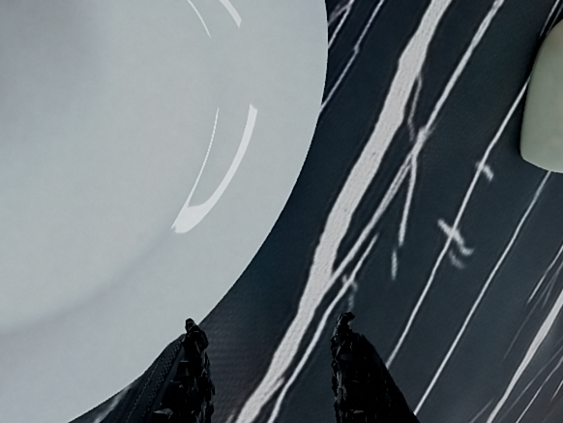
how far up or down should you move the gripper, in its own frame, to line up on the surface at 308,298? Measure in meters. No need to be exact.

Down 0.11 m

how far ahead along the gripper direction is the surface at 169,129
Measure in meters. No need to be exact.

0.08 m

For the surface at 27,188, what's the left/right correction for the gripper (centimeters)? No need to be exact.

Left 6 cm

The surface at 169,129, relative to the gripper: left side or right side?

Left

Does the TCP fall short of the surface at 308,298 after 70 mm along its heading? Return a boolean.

True

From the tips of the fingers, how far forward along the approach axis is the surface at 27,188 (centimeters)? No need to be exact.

5 cm

